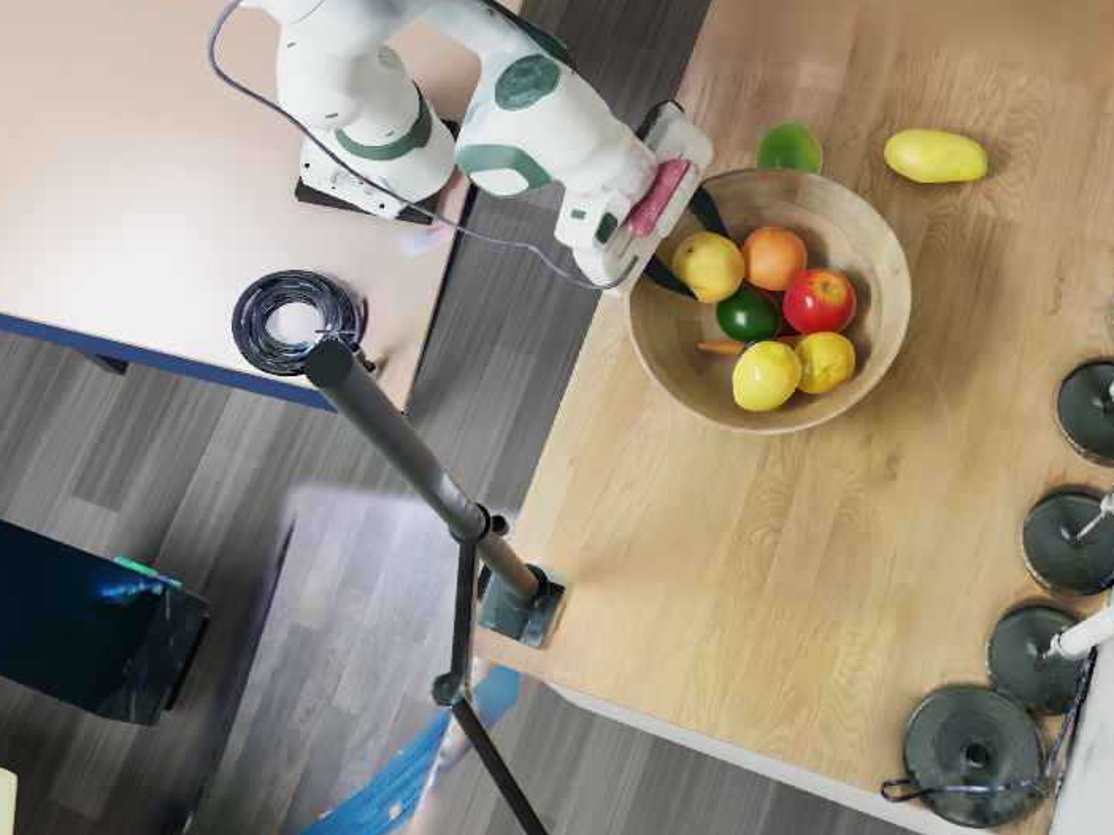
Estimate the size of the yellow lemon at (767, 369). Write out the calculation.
True size ≈ 7.5 cm
Edge pixels: (767, 341), (767, 409)
Size in the image = 409 - 341 = 68 px
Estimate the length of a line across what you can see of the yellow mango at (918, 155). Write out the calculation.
True size ≈ 11.7 cm
Edge pixels: (883, 155), (985, 155)
Size in the image = 985 - 883 = 102 px
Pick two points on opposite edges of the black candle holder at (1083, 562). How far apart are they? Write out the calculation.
True size ≈ 11.8 cm
Edge pixels: (1055, 592), (1089, 493)
Size in the image = sqrt((1089 - 1055)^2 + (592 - 493)^2) = 105 px
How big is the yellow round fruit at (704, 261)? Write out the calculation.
True size ≈ 8.0 cm
Edge pixels: (684, 241), (734, 291)
Size in the image = sqrt((734 - 684)^2 + (291 - 241)^2) = 71 px
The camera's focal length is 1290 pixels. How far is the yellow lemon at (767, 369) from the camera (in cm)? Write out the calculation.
Depth = focal length * true size / size in the image = 1290 * 7.5 / 68 = 142.3 cm
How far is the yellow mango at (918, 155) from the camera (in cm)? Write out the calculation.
Depth = focal length * true size / size in the image = 1290 * 11.7 / 102 = 148.0 cm
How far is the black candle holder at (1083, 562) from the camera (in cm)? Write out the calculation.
Depth = focal length * true size / size in the image = 1290 * 11.8 / 105 = 145.0 cm
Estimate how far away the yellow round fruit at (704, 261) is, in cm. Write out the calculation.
Depth = focal length * true size / size in the image = 1290 * 8.0 / 71 = 145.4 cm
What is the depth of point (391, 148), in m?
1.67
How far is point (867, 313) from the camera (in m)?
1.47
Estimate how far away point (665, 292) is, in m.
1.50
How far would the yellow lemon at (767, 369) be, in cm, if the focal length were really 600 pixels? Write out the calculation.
Depth = focal length * true size / size in the image = 600 * 7.5 / 68 = 66.2 cm
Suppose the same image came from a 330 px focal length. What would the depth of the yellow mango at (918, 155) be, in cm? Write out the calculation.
Depth = focal length * true size / size in the image = 330 * 11.7 / 102 = 37.9 cm
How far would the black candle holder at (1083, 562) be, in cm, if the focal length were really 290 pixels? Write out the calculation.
Depth = focal length * true size / size in the image = 290 * 11.8 / 105 = 32.6 cm
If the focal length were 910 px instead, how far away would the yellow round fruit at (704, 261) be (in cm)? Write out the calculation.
Depth = focal length * true size / size in the image = 910 * 8.0 / 71 = 102.5 cm
